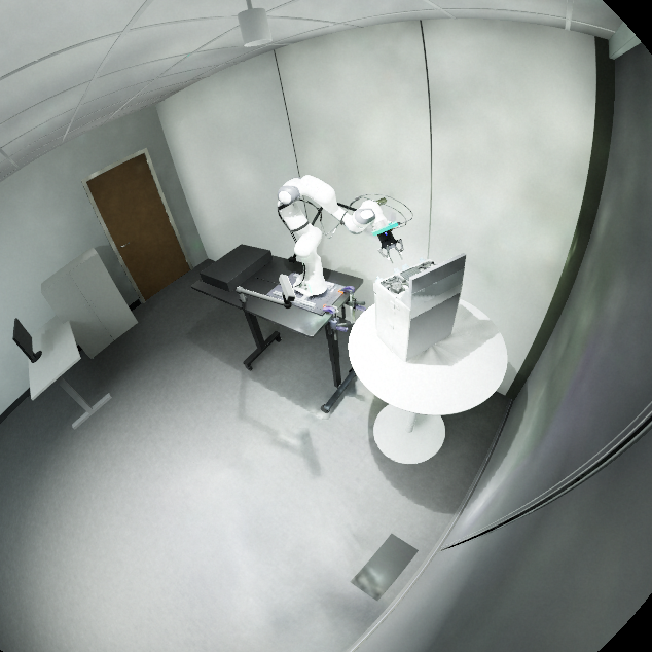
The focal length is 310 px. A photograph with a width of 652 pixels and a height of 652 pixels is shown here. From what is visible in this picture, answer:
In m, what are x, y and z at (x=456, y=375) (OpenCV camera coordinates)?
(0.662, 0.251, 1.441)

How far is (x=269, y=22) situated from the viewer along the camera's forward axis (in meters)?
0.94

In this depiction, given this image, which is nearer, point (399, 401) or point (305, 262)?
point (399, 401)

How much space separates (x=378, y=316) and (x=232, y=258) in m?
1.34

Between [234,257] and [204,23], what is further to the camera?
[234,257]

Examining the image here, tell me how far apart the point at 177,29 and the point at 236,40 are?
645 mm

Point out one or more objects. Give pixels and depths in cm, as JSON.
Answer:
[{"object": "toy stove", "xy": [427, 296], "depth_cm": 131.0}]

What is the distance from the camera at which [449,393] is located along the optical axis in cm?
137.4

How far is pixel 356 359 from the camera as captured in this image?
160.5 centimetres

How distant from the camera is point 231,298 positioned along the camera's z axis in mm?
2056

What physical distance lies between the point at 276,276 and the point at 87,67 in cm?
181.1

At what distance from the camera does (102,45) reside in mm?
527

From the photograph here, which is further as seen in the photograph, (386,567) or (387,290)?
(386,567)

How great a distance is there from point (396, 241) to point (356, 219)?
0.781ft

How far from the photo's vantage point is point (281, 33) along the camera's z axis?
3.945ft

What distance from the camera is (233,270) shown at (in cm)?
216.1

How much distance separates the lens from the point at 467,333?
163.4 centimetres

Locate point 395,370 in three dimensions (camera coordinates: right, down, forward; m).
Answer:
(0.355, 0.227, 1.519)
